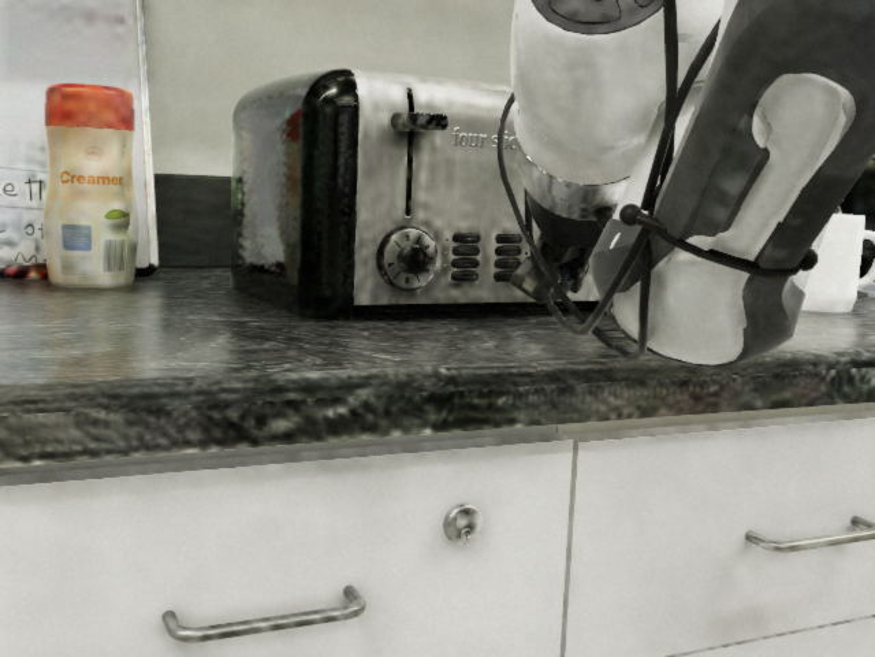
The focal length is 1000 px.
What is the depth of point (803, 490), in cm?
72.1
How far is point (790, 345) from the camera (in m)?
0.722
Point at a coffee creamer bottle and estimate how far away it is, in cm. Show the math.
Pixel: (97, 190)
Opposite edges: (90, 127), (90, 288)
Size in the image = 288 - 127 = 161 px
Actual size ≈ 13.7 cm
Depth = focal length × actual size / size in the image = 1000 × 13.7 / 161 = 85.1 cm
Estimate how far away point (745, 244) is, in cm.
39.1
